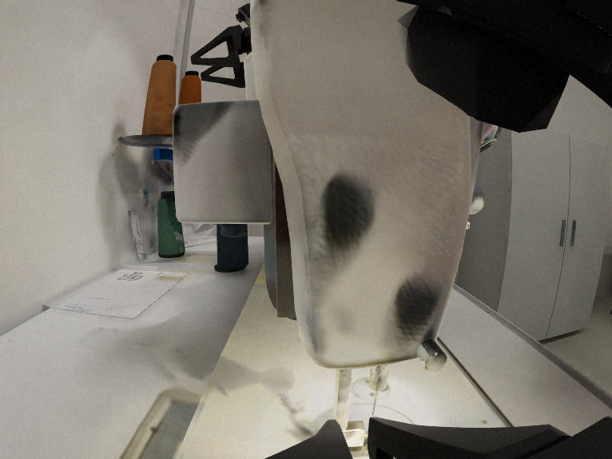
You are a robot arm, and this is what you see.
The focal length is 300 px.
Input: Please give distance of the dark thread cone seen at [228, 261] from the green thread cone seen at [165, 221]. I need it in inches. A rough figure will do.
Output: 6
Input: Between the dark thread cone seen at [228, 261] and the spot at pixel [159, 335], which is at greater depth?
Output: dark thread cone seen at [228, 261]
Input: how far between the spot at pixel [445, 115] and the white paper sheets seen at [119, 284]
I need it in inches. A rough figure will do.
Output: 16
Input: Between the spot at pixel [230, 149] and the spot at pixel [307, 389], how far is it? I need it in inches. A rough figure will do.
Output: 6
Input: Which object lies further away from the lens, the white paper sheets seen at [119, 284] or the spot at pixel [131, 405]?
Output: white paper sheets seen at [119, 284]
